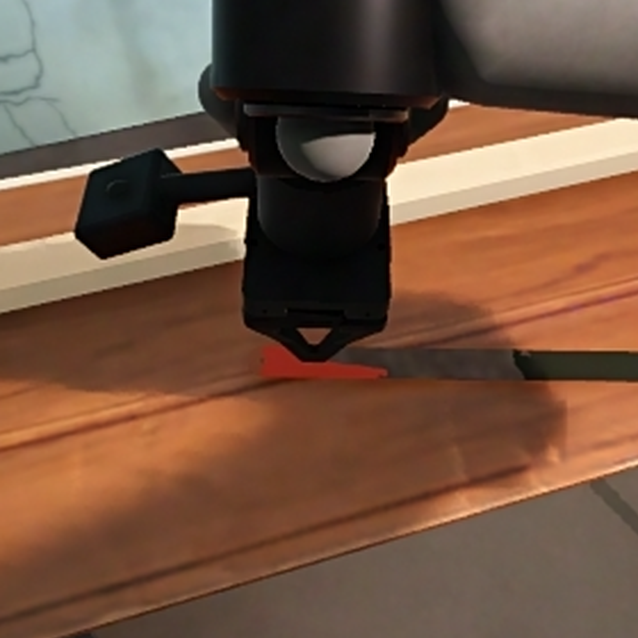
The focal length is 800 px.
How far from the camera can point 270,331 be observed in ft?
1.27

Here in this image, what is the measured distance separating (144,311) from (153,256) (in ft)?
0.11

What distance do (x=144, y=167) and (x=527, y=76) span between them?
0.21 m

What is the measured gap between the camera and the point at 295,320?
0.37m

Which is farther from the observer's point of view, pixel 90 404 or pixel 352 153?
pixel 90 404

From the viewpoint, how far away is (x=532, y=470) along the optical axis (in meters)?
0.45

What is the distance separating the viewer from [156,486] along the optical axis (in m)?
0.45

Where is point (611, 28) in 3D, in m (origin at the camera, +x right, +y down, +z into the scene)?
(0.072, -0.072, 0.189)

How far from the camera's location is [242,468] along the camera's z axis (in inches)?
17.74

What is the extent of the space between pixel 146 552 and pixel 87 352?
0.13m

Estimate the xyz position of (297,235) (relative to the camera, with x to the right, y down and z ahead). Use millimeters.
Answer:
(-9, -36, 345)

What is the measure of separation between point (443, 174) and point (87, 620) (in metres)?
0.34

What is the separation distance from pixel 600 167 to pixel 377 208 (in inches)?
11.18

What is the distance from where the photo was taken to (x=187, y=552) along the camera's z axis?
1.396 feet

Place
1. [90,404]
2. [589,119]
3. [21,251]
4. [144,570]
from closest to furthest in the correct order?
1. [144,570]
2. [90,404]
3. [21,251]
4. [589,119]

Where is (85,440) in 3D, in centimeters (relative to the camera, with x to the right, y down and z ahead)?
(-13.0, 6.7, 45.9)

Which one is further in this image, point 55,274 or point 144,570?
point 55,274

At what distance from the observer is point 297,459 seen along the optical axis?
454 millimetres

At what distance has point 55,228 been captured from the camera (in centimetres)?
54.3

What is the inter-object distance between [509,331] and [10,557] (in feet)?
1.01

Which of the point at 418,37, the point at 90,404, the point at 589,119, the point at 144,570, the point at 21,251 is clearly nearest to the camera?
the point at 418,37

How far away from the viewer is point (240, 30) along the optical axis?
0.20m
